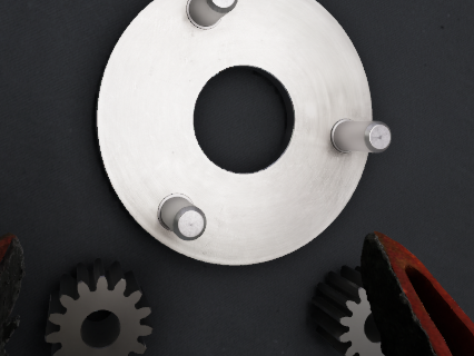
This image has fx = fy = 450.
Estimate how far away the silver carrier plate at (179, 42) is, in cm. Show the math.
True span: about 13.7 cm
Opposite edges: (133, 17), (334, 219)
Span in the image = sqrt((334 - 133)^2 + (219 - 17)^2) = 285 px
Depth = focal length * true span / span in the image = 450 * 13.7 / 285 = 21.6 cm
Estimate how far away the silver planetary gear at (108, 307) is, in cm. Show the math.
True span: about 4.1 cm
Opposite edges: (49, 307), (151, 307)
Span in the image = 151 - 49 = 102 px
Depth = focal length * true span / span in the image = 450 * 4.1 / 102 = 18.1 cm
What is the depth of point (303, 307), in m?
0.226
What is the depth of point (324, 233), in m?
0.229
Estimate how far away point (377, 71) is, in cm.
23.5
